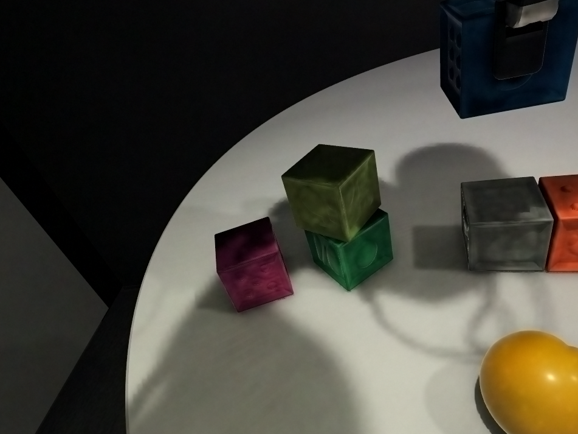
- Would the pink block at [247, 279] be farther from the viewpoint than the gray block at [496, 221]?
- yes
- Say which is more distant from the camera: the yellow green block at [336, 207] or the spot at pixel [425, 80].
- the spot at pixel [425, 80]
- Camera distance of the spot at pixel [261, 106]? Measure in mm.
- 1037 millimeters
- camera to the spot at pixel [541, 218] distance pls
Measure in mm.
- 261 millimeters
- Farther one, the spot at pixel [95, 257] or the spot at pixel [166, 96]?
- the spot at pixel [95, 257]
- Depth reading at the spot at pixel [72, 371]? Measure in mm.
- 1295 millimeters
